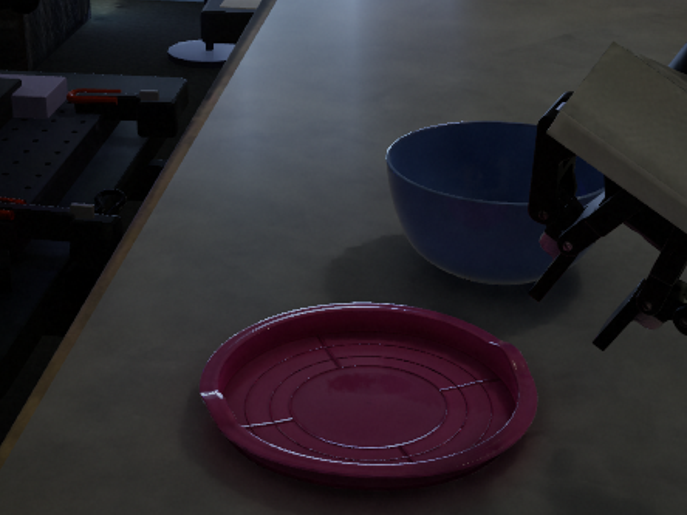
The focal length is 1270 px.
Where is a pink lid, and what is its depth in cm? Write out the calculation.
Pixel: (342, 405)
Edge pixels: (201, 397), (536, 397)
Span in pixels = 536 - 201 = 335 px
Physical span ≈ 17.2 cm
Distance = focal length · physical span / span in pixels = 1270 · 17.2 / 335 = 65.2 cm
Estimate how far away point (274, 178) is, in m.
0.97
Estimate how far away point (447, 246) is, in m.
0.77
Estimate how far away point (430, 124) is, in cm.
108.9
